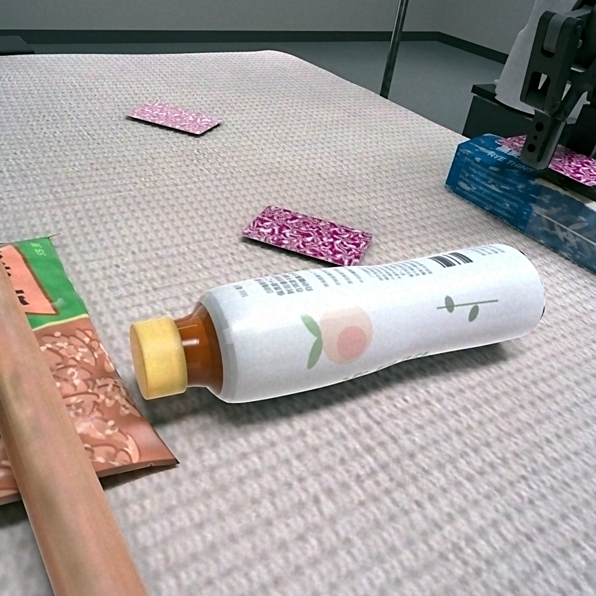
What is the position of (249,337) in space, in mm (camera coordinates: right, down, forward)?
(-20, 17, 239)

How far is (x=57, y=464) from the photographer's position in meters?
0.197

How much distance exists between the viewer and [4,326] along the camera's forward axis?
23.9 cm

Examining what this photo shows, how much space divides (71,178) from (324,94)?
393 millimetres

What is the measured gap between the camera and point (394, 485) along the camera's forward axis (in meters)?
0.247

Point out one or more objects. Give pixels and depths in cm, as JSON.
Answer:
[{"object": "playing card", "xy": [159, 113], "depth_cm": 58.3}, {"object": "white bottle", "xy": [316, 329], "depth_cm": 25.0}, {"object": "pink playing cards", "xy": [322, 246], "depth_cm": 40.2}]

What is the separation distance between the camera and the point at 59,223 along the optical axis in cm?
39.1

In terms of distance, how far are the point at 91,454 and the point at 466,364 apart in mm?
205

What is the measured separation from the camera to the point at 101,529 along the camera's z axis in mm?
184

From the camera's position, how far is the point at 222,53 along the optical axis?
0.837 meters

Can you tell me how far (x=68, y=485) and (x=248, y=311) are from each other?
9.7cm

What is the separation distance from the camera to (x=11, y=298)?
0.256 metres

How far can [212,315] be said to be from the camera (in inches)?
9.66

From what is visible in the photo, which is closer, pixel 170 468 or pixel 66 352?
pixel 170 468

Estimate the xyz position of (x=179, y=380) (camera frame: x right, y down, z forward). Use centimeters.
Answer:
(-5.1, 3.5, 23.9)

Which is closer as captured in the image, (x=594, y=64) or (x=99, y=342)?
(x=99, y=342)

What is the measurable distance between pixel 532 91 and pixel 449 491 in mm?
280

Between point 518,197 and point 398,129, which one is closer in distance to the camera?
point 518,197
